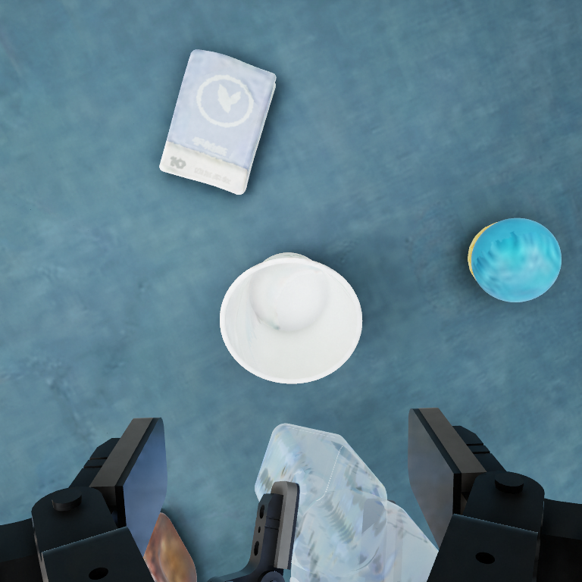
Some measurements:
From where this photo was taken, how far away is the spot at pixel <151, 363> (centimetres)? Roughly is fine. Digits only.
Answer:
39
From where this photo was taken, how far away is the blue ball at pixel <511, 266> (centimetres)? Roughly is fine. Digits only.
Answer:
33
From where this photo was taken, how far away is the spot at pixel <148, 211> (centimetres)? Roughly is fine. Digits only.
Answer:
38
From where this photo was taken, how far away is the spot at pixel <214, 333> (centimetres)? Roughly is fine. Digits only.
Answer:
39
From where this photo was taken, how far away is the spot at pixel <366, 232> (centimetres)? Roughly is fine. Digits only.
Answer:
38
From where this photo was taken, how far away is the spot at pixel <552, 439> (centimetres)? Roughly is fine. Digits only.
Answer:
41
